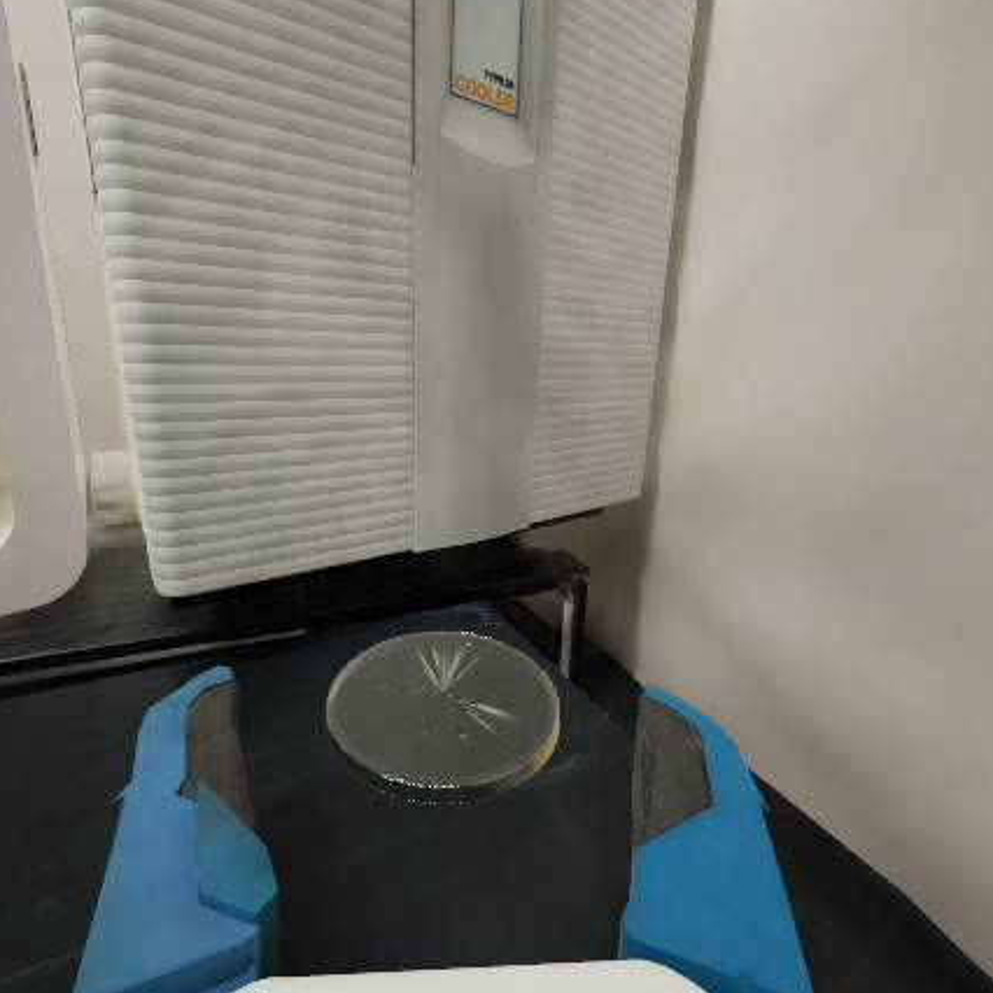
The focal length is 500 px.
lateral delta fingertips to the petri dish @ (469, 723)
About 1.0 cm to the right.
How far to the left or right of where the gripper is pointing is pixel (364, 434)?
Just about 3.8 cm to the left.
Along the gripper's pointing direction, how far is the fingertip plane from the petri dish @ (469, 723)?
Looks like 3.0 cm.
What movement along the gripper's own three axes takes its tips to pixel (537, 196)?
5.1 cm to the right, 20.2 cm up and 14.8 cm forward from the fingertips.
Tell me how to nudge the arm so it's aiming right at pixel (192, 248).
You'd go 9.6 cm to the left and 15.1 cm up.
My camera shows the petri dish @ (469, 723); should I move up or down in this frame to point straight at it?
That's a move down.
